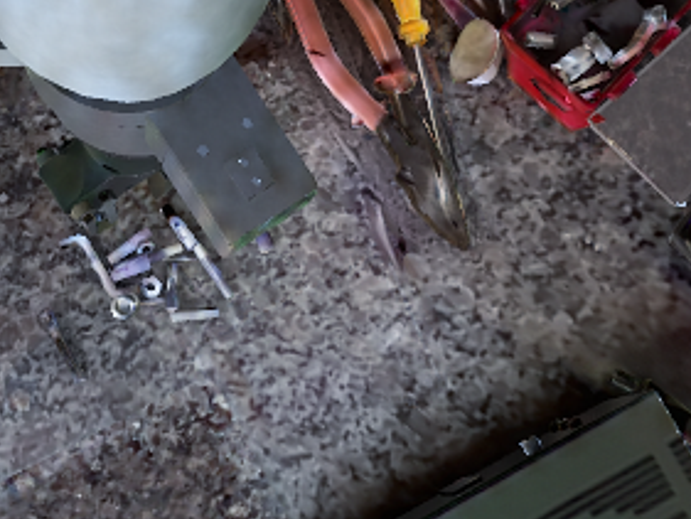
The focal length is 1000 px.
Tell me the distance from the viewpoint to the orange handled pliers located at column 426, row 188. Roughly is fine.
67 centimetres, roughly.
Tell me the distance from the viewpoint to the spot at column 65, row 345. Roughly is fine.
60 centimetres, roughly.
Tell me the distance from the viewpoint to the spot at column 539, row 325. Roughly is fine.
67 centimetres, roughly.
